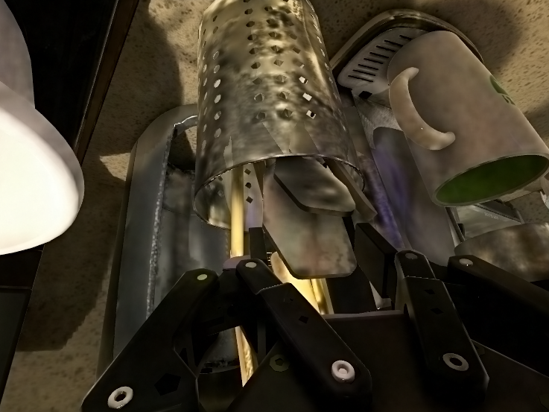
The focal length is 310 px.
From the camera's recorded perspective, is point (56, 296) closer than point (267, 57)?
No

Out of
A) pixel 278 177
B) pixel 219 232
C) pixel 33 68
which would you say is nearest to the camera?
pixel 278 177

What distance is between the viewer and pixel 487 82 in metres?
0.245

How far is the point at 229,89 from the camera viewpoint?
19.7 centimetres

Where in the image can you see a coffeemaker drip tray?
(355, 73)

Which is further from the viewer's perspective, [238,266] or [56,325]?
[56,325]

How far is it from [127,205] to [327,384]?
1.177ft

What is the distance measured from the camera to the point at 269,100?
0.599 feet

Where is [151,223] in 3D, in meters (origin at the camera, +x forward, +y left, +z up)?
(0.311, 0.126, -0.016)

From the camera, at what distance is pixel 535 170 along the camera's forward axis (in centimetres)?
25.4

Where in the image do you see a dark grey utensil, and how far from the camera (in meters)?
(311,188), 0.144 meters

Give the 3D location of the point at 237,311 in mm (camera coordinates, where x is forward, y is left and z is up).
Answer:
(121, 14, -39)

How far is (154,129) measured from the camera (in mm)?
368

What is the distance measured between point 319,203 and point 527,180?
0.228 meters

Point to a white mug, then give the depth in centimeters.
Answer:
(457,106), 24.2 centimeters

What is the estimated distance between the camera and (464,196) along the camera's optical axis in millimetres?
291

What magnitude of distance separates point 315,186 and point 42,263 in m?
0.437

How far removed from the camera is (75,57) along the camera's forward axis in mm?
225

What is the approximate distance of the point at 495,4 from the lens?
28.7cm

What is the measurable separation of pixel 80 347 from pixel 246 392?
17.22 inches
